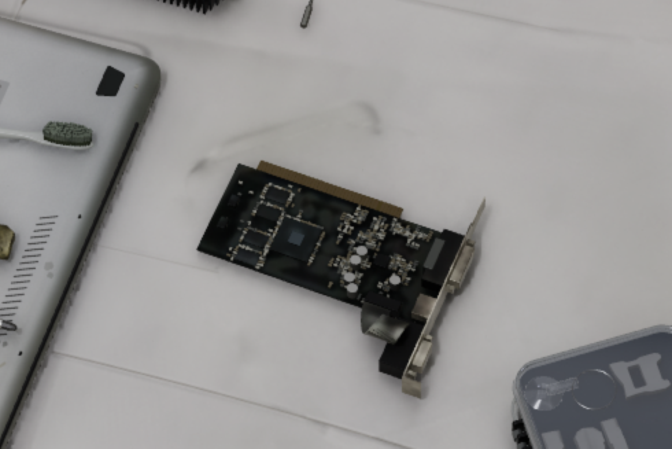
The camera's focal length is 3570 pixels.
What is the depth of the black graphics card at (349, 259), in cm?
206.1
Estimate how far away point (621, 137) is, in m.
2.065
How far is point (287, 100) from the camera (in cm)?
210.1
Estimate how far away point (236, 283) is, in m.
2.036
